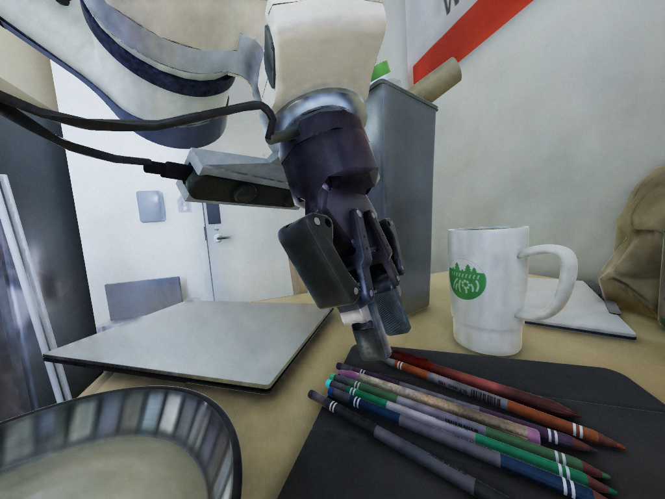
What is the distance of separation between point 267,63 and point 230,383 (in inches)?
10.59

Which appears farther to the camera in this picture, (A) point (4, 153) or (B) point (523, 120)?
(A) point (4, 153)

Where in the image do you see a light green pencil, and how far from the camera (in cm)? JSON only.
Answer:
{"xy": [580, 466], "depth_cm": 13.3}

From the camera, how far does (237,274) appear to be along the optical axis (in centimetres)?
182.2

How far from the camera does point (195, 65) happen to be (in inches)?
6.57

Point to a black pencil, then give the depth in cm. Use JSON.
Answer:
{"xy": [487, 490], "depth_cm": 12.4}

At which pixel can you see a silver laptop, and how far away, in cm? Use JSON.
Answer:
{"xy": [232, 353], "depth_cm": 28.4}

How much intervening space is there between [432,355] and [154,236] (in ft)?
6.365

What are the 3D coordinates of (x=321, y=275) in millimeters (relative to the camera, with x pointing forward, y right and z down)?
(139, -6, 15)

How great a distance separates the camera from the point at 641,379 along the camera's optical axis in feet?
0.729

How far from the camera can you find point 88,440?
15.0cm

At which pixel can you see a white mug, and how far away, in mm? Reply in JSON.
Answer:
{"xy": [499, 310], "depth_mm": 263}

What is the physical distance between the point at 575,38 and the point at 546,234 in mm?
425

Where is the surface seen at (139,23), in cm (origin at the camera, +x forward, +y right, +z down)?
(14.0, -11.4, -13.4)

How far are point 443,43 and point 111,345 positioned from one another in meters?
1.204

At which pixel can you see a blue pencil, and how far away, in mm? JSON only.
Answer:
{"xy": [454, 440], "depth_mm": 154}

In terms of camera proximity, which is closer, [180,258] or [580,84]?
[580,84]

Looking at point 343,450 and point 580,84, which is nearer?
point 343,450

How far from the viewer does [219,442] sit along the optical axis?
0.415 feet

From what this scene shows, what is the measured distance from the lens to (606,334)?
0.299m

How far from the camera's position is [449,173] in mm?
857

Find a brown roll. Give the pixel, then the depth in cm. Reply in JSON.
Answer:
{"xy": [428, 86], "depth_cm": 41.2}

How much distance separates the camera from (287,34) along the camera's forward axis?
0.385 ft
